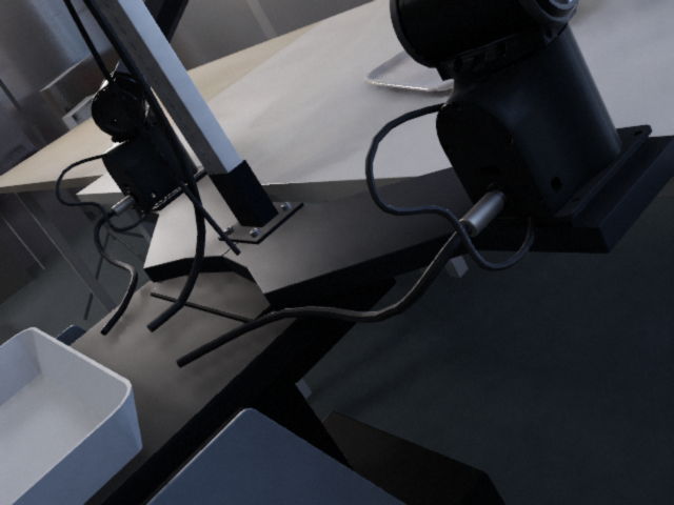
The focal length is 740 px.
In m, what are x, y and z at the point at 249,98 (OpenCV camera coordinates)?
(-0.169, -0.296, 1.427)

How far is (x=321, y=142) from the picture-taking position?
2.935 feet

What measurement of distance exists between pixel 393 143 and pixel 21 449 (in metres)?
0.438

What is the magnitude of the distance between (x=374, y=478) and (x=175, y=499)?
362 millimetres

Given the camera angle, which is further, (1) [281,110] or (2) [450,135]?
(1) [281,110]

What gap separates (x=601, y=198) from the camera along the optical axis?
43.1 cm

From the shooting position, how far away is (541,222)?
437mm

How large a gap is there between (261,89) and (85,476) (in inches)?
41.97

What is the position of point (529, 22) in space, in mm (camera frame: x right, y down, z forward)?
(102, -122, 395)

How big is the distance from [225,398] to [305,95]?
753 millimetres

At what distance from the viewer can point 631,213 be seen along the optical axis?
426 millimetres

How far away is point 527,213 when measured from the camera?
434 millimetres

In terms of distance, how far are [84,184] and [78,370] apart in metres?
1.190

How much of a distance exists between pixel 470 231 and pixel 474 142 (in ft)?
0.170

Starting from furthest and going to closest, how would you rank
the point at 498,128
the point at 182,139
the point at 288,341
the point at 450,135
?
the point at 182,139 → the point at 288,341 → the point at 450,135 → the point at 498,128

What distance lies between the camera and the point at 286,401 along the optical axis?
62.0 centimetres

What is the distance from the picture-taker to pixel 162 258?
0.752m

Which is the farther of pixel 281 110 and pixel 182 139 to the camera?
pixel 182 139

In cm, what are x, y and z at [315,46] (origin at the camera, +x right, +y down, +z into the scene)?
(-4.5, -42.9, 155.0)

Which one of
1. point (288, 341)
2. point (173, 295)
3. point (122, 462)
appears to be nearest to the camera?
point (122, 462)

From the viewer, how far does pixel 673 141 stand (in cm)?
44.6

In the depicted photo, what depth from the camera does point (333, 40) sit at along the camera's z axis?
4.926 ft

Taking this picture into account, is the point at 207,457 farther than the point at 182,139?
No
